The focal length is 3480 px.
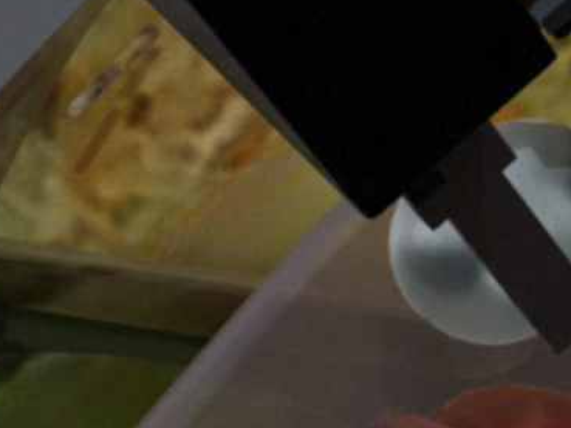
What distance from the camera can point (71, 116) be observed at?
4.413ft

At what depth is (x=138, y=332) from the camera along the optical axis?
133.1cm

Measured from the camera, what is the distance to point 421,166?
1.944ft

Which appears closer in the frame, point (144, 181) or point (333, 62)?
point (333, 62)

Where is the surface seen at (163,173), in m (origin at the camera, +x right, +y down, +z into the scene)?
(-0.046, -0.015, 1.306)

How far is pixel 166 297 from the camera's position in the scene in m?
1.27

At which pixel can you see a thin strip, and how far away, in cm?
(84, 104), 129.7 cm

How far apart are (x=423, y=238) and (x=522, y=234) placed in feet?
0.09

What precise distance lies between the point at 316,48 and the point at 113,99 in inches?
30.40

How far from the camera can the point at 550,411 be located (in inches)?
43.86

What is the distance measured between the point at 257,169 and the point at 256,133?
0.061 feet

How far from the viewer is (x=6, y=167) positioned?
135.5 centimetres

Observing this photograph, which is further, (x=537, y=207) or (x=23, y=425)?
(x=23, y=425)

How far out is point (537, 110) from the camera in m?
1.32

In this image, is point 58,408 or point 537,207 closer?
point 537,207

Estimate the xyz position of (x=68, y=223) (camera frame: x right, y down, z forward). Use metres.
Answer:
(-0.081, 0.003, 1.306)

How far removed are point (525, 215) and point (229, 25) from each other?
0.12 m

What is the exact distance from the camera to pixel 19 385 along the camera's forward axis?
4.152ft
